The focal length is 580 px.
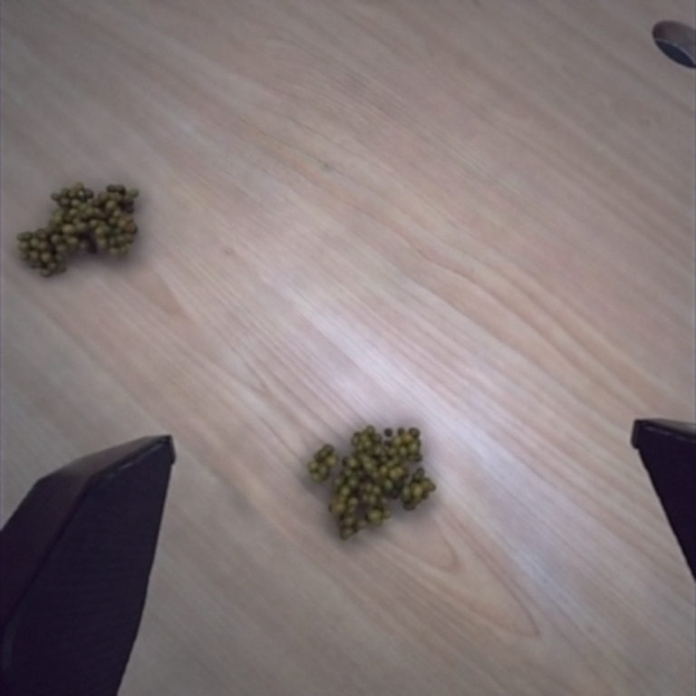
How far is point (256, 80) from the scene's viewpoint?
31.6 cm

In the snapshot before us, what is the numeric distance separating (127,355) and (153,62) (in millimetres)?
169

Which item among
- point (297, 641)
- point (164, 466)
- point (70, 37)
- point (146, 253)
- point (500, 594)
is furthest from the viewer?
point (70, 37)

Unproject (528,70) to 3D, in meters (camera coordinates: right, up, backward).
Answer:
(0.114, 0.175, -0.365)

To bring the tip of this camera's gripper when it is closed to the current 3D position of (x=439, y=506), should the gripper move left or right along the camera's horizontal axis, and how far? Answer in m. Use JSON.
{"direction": "right", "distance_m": 0.027}

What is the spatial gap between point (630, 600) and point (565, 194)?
209 millimetres

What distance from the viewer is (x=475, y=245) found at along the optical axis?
298mm

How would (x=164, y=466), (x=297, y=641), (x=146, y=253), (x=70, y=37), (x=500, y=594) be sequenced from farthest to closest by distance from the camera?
(x=70, y=37)
(x=146, y=253)
(x=500, y=594)
(x=297, y=641)
(x=164, y=466)

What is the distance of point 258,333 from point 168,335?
3.8cm

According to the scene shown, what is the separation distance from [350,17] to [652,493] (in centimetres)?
31.2

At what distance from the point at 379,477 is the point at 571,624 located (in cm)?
9.6

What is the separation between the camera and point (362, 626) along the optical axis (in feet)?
0.70

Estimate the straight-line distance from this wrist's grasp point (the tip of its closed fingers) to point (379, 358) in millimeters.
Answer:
154

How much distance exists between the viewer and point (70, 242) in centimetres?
24.1

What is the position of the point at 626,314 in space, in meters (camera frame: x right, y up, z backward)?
(0.144, 0.018, -0.299)

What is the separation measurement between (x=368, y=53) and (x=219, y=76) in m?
0.09

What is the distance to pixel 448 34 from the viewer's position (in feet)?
1.19

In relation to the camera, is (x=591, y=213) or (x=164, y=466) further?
(x=591, y=213)

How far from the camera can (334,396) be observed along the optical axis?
0.25 meters

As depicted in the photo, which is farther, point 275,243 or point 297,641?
point 275,243

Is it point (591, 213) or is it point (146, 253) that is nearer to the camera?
point (146, 253)

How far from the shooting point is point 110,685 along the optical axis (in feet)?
0.24

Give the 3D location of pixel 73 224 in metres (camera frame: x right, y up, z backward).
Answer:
(-0.115, 0.052, -0.243)

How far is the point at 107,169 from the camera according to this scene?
0.27 m

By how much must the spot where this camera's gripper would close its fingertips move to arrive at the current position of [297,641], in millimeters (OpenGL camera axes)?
(-29, -87, -101)

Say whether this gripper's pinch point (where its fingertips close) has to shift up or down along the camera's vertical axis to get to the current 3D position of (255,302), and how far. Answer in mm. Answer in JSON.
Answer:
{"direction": "up", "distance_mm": 38}

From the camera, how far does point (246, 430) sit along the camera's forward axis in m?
0.23
